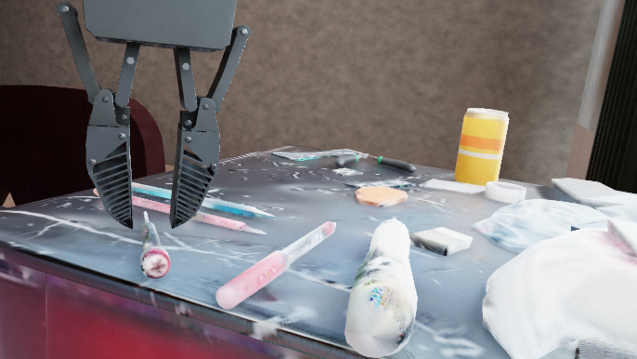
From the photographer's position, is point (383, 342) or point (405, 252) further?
point (405, 252)

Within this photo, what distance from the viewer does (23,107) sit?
3.181ft

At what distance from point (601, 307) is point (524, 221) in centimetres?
23.7

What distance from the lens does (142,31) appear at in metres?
0.276

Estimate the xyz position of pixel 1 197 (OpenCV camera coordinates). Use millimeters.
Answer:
(-662, 38, 1082)

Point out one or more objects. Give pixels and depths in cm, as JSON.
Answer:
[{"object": "flat orange polygon", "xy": [362, 194], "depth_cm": 53.2}, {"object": "electric screwdriver", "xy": [389, 296], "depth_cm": 22.7}, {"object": "flat white rectangle", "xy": [448, 184], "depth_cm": 64.5}, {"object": "yellow can", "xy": [475, 129], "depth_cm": 65.0}]

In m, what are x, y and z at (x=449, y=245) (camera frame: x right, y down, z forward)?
(0.096, 0.048, 0.384)

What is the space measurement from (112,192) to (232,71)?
9.9 cm

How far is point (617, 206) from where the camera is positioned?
0.561 m

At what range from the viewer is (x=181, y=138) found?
0.307 m

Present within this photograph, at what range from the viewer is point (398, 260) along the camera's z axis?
10.78 inches

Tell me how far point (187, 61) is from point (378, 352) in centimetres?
18.9

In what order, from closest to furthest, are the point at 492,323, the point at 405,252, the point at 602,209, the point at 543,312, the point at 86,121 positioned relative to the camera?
the point at 543,312 → the point at 492,323 → the point at 405,252 → the point at 602,209 → the point at 86,121

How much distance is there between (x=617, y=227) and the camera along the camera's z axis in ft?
0.963

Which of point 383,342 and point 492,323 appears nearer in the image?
point 383,342

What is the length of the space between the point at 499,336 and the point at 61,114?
89.6 cm

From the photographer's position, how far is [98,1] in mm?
266

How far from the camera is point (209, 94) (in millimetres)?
323
